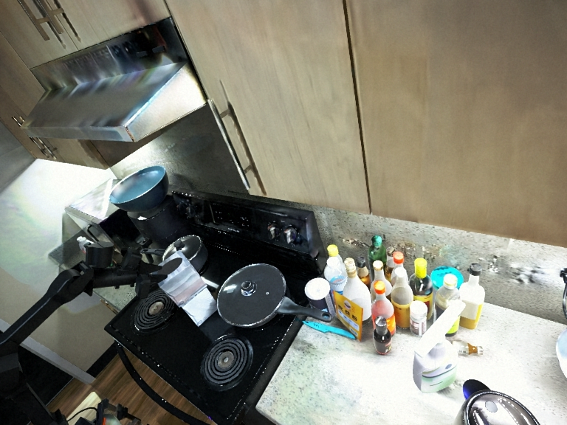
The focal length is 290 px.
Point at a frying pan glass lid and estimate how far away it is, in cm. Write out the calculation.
Pixel: (252, 285)
Edge pixels: (225, 321), (277, 268)
Apparent size = sqrt((277 - 225)^2 + (321 - 268)^2) = 74 px
Real size ≈ 26.3 cm
Depth = focal length * real size / apparent size = 290 * 26.3 / 74 = 103.1 cm
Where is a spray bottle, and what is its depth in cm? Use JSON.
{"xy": [428, 376], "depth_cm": 73.6}
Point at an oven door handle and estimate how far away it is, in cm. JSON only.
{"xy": [119, 349], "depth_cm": 122.9}
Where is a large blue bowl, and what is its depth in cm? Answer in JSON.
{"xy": [149, 180], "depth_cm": 153.8}
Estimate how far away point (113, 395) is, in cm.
199.7
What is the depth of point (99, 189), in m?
1.86
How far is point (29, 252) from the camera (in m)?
1.71
